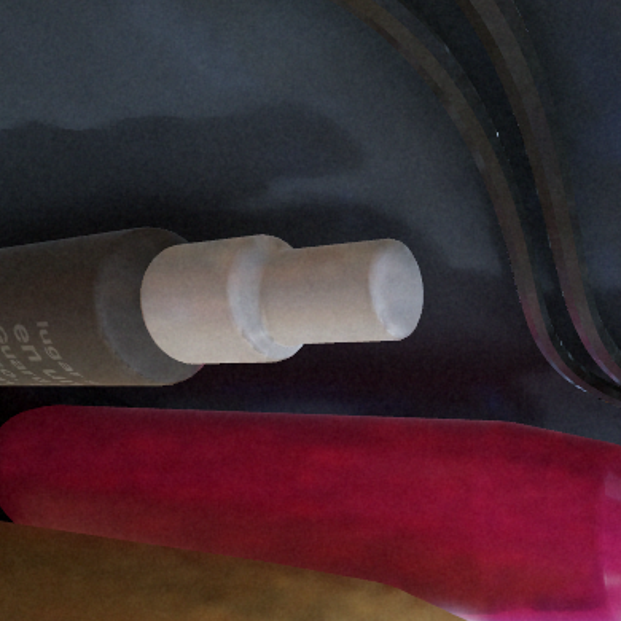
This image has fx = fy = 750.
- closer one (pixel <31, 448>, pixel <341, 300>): pixel <341, 300>
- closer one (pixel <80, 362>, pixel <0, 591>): pixel <80, 362>
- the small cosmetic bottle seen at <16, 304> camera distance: 6.1 inches
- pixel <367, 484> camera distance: 6.5 inches
